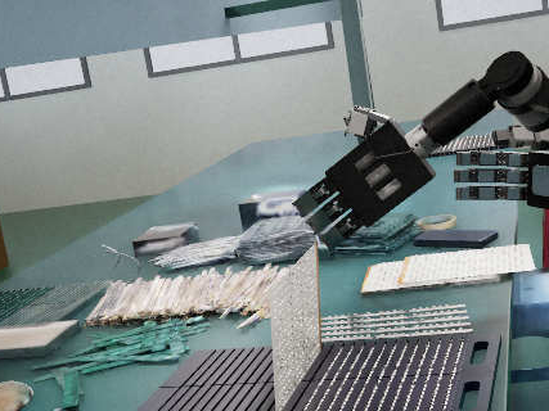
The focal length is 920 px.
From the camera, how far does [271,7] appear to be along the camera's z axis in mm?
2083

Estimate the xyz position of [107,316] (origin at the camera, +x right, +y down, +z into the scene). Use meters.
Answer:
(-0.306, 0.204, 1.692)

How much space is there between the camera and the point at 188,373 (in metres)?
1.322

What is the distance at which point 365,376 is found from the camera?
1194 millimetres

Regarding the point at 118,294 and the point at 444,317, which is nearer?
the point at 444,317

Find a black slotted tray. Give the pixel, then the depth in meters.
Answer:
(484, 383), 1.110 meters

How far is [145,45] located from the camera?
1.649 m

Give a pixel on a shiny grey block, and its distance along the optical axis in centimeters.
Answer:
(175, 236), 217.8 centimeters

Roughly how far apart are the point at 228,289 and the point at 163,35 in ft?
1.617

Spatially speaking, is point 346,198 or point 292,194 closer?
point 346,198

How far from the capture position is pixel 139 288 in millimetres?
1842

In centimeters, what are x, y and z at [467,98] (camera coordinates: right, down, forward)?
(25.7, -14.3, 122.3)

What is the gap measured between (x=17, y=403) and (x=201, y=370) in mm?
268

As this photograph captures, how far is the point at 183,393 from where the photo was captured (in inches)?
49.08

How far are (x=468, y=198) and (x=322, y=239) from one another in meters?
0.487

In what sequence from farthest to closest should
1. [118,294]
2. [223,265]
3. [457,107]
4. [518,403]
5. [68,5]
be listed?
[518,403], [223,265], [118,294], [68,5], [457,107]

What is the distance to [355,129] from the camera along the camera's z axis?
1273 mm

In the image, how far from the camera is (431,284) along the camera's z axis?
1.564 m

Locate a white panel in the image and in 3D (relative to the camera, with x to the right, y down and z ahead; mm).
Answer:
(509, 262), at (407, 99, 1587)

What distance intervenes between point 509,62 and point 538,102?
65mm
